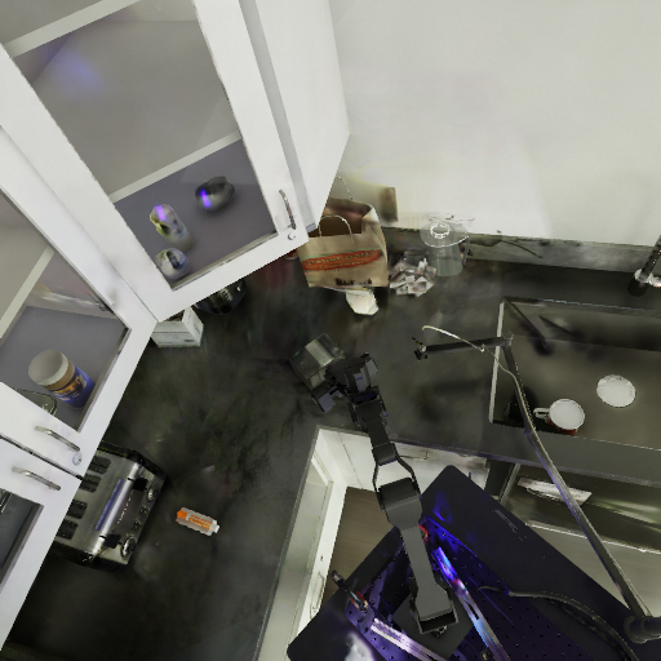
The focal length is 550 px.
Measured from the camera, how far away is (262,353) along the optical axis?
1.670 meters

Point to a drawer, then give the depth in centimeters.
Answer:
(311, 598), 182.4 centimeters

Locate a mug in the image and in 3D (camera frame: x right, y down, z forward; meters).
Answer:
(562, 411), at (0.663, 0.231, 1.561)

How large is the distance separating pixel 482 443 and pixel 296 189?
2.620ft

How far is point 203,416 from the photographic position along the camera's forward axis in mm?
1591

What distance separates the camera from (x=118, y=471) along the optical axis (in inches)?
52.79

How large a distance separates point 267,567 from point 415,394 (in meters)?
0.589

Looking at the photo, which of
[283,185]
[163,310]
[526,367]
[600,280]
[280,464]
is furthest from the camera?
[526,367]

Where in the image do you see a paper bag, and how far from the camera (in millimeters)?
[355,243], 1500 millimeters

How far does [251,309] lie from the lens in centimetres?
176.4

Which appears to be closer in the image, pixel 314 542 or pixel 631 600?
pixel 631 600

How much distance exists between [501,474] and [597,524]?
0.326 meters

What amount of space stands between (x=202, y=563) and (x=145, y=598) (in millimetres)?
158

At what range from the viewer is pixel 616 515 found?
1611 millimetres

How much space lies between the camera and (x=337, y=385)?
136.8 centimetres

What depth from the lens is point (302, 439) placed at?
4.935ft

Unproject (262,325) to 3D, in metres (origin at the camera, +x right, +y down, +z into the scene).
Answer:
(-0.214, -0.014, 1.723)

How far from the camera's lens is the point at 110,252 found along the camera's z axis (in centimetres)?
101.3

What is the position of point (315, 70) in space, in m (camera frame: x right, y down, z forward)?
(-0.031, -0.538, 1.130)

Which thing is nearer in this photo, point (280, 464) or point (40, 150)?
point (40, 150)
